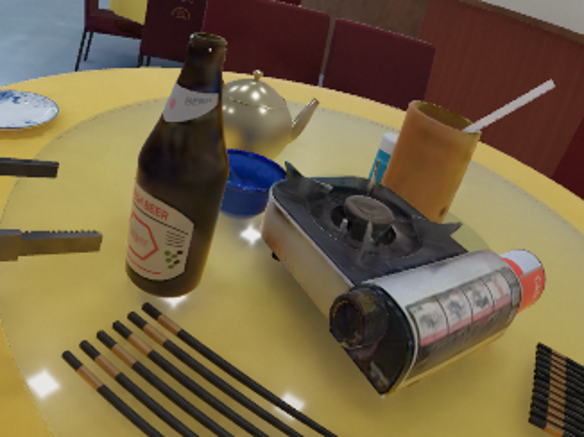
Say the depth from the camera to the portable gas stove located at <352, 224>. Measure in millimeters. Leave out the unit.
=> 454
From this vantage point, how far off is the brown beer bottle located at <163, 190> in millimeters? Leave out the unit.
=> 331
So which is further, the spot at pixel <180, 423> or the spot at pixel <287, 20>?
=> spot at pixel <287, 20>
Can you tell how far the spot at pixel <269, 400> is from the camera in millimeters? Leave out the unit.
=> 331
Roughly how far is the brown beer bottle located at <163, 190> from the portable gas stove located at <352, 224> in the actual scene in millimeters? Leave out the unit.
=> 198
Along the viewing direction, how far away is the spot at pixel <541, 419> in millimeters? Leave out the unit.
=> 372
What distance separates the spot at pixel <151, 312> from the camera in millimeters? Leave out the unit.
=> 364
